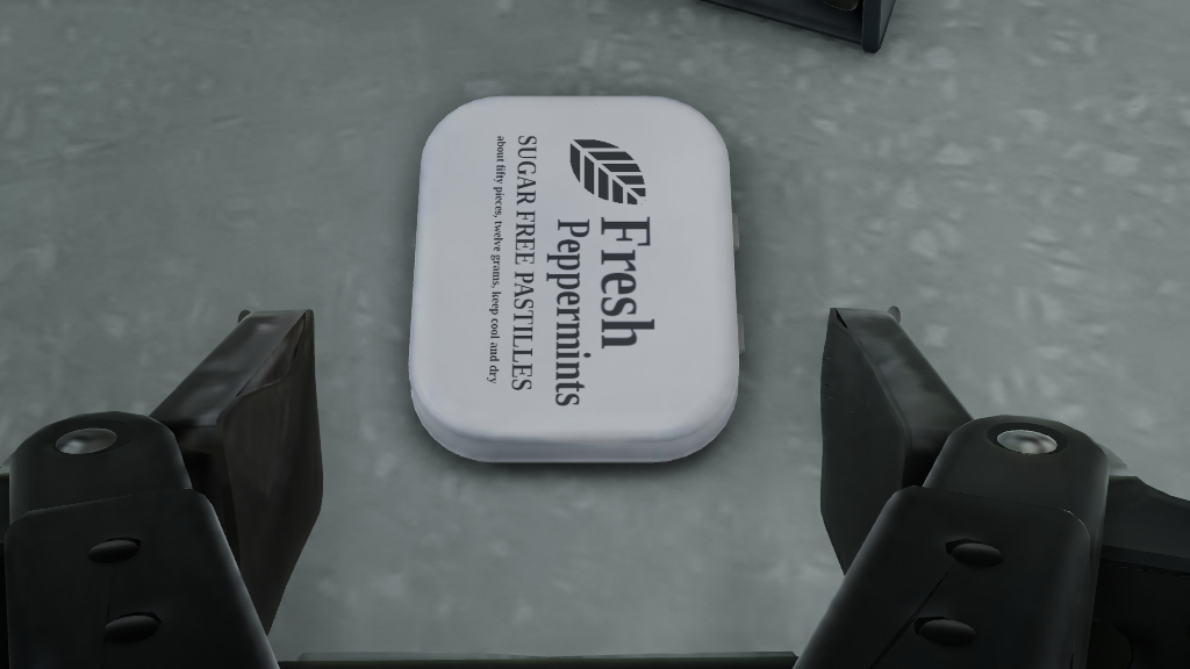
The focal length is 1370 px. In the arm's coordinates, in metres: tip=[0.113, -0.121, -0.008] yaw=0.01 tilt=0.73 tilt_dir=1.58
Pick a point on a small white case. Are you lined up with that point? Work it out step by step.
Small white case: at (632, 229)
Spot straight below the gripper: (576, 537)
Offset right in the picture: about 0.008 m
Offset up in the picture: about 0.045 m
Picture right, in the arm's axes = (cos(yaw), sin(yaw)) = (cos(0.01), sin(0.01)) = (1.000, 0.010)
Picture up, in the arm's axes = (-sin(yaw), cos(yaw)) = (-0.010, 1.000)
Move = offset right * picture right + offset up * picture up = 0.008 * (1.000, 0.010) + 0.045 * (-0.010, 1.000) = (0.008, 0.045) m
New position = tip + move = (0.113, -0.121) + (0.008, 0.045) = (0.121, -0.076) m
Distance to move = sqrt(0.008^2 + 0.045^2) = 0.046 m
Lined up (within 0.02 m)? 0.046 >= 0.02, so no
